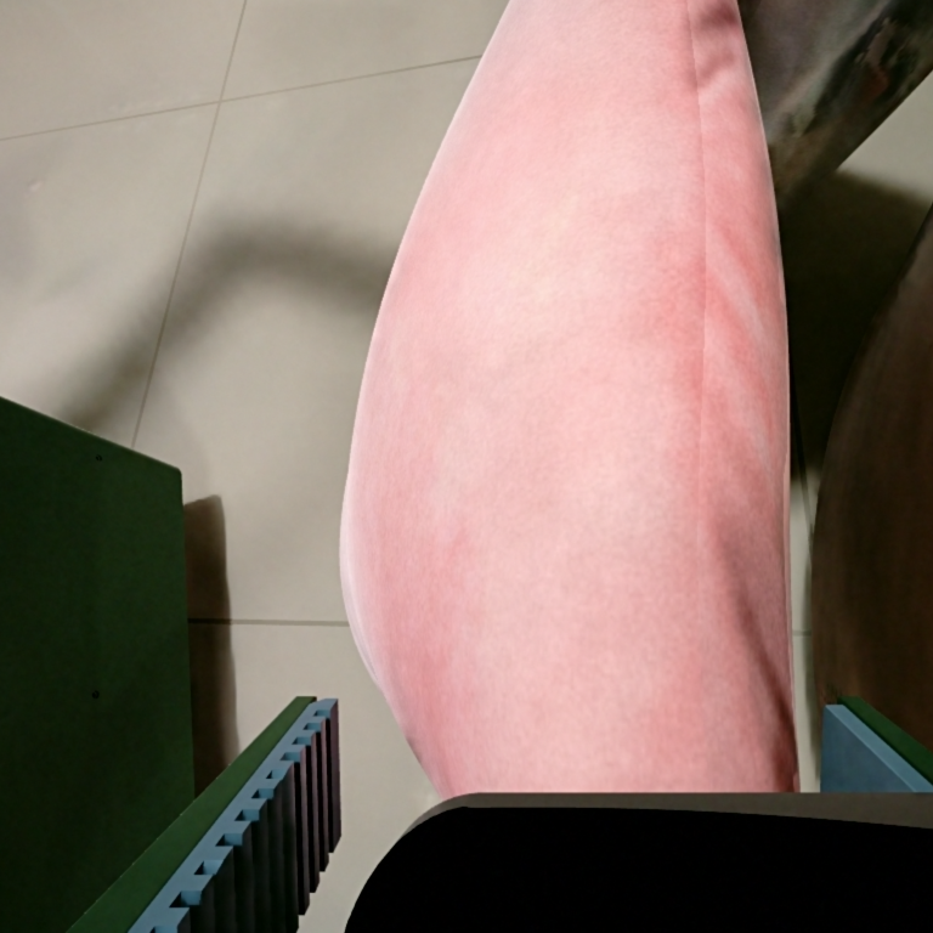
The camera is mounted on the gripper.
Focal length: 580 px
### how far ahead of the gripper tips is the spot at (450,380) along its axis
~0.029m.

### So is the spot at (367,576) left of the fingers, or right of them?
Left.

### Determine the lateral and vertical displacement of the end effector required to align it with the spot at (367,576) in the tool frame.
Left by 0.049m, then up by 0.019m.

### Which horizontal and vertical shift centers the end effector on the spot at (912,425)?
Right by 0.121m, then up by 0.057m.

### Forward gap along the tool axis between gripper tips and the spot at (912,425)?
~0.103m.

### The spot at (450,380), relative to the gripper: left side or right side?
Left.

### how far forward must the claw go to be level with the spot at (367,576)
~0.051m.

